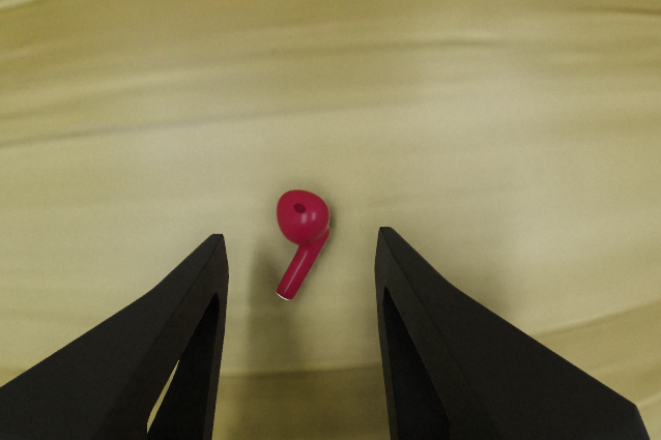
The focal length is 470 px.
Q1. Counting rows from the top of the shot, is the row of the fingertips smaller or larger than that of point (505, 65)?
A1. The row number is larger for the fingertips.

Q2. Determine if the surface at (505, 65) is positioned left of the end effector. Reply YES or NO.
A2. NO

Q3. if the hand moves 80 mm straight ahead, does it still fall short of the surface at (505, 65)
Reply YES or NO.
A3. NO

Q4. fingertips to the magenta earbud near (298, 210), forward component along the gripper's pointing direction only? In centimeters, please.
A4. The magenta earbud near (298, 210) is 1.9 cm ahead.

